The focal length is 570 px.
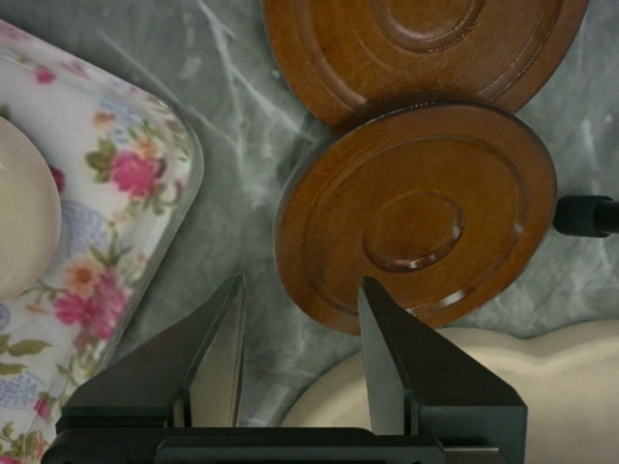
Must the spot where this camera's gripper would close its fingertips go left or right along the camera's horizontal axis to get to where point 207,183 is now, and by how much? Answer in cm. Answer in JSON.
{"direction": "left", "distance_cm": 3.6}

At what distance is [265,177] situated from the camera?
217 millimetres

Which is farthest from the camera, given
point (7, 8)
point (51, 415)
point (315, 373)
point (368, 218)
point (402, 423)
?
point (315, 373)

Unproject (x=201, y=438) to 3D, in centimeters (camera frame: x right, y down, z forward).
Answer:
(-1.9, 3.6, 9.8)

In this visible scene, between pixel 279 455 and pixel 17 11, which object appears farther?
pixel 17 11

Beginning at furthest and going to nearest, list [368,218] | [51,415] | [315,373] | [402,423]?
[315,373] → [51,415] → [368,218] → [402,423]

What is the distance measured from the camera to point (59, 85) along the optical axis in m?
0.185

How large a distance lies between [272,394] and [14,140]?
0.162m

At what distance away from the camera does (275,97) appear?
0.203m

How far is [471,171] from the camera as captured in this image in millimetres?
209

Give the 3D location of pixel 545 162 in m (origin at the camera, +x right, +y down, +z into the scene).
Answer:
(0.087, -0.025, 0.209)

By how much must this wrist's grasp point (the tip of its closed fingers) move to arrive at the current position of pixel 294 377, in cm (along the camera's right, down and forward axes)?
(-0.5, 4.0, 8.0)

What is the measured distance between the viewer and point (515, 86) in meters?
0.203

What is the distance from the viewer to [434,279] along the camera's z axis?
239 mm

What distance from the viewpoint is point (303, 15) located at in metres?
0.180

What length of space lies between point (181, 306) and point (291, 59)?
4.49 inches

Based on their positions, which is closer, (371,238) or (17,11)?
(17,11)

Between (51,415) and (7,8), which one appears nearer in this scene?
(7,8)

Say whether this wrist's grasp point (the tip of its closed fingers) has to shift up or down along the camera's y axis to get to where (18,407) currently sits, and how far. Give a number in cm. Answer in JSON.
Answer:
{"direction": "down", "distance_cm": 4.6}

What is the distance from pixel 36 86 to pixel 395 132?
118 mm

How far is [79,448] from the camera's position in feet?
0.324

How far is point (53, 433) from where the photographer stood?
0.239 m

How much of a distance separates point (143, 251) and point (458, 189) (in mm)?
119

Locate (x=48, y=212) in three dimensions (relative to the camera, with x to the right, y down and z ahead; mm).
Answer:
(-83, -6, 181)

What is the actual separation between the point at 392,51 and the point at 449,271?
0.095m

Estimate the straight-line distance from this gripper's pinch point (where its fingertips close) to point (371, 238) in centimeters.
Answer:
5.0

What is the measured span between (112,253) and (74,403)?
4.55 inches
